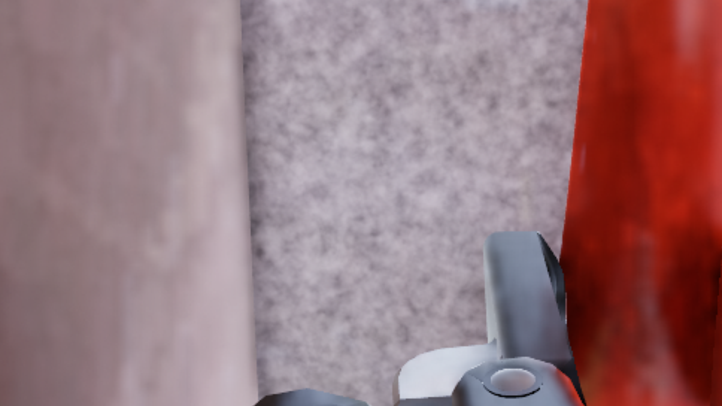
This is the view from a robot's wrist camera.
1. i need the depth for the spot at (78, 63)
Roughly is fine.
14 centimetres
2. The spot at (78, 63) and the spot at (610, 111): distance? Roughly is fine.
6 centimetres
3. I want to know how far the spot at (55, 30) is from the spot at (675, 369). Roughly is fine.
8 centimetres
